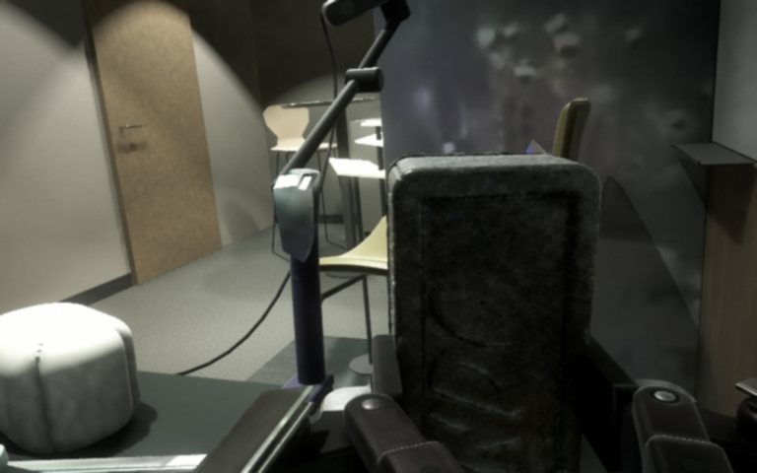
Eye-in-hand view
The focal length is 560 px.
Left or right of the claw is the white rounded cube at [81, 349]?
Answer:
left
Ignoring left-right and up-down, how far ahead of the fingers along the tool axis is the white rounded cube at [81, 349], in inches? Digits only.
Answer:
10.7
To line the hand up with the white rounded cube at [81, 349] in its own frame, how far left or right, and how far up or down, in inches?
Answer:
10.7 left; 5.0 down
